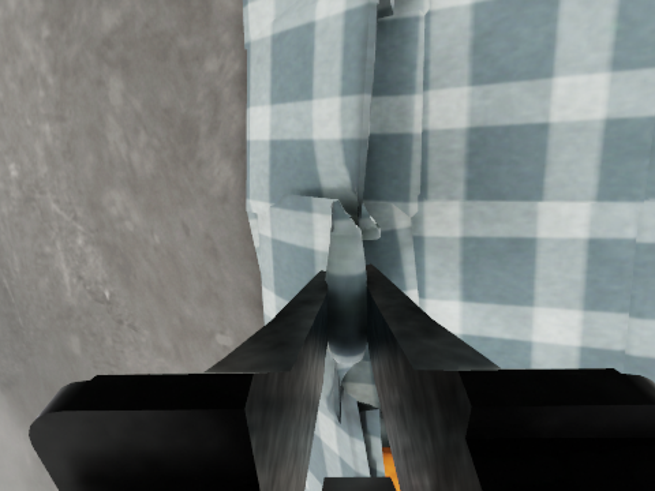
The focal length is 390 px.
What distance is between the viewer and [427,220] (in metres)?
0.150

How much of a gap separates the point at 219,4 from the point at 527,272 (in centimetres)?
17.1

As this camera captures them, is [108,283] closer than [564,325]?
No

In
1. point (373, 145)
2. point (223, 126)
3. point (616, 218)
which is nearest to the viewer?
point (616, 218)

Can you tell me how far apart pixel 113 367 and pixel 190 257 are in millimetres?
113

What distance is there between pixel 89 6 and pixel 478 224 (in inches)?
8.70

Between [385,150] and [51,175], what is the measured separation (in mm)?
216

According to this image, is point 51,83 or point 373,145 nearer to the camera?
point 373,145

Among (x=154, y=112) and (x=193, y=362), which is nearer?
(x=154, y=112)

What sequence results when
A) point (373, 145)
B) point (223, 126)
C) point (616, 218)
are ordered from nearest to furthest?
1. point (616, 218)
2. point (373, 145)
3. point (223, 126)

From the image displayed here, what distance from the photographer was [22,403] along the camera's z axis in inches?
12.62

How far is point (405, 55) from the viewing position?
0.140 metres

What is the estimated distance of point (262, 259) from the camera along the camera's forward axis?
0.598ft

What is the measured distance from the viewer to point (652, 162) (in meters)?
0.119

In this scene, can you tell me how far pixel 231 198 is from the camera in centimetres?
19.1

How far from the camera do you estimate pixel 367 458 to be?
139 mm

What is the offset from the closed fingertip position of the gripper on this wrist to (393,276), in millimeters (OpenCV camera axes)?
(21, -1, 31)

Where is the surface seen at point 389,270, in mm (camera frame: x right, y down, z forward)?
(26, 11, 161)

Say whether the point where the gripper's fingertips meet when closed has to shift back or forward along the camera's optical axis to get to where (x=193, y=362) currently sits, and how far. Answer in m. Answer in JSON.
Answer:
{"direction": "forward", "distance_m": 0.098}

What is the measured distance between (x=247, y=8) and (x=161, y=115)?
0.072 metres

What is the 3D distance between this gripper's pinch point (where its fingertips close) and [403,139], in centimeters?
6.1

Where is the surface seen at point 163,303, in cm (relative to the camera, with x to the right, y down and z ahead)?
(-9.7, 3.4, 22.8)

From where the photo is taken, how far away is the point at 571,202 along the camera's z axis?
130 mm

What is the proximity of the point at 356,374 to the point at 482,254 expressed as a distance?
0.080m

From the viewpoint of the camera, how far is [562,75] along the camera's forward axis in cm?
12.3

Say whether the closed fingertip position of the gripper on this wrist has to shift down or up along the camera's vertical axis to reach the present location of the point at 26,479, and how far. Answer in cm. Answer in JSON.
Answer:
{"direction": "down", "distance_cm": 19.6}

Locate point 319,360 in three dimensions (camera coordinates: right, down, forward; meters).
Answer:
(-0.002, 0.031, 0.105)
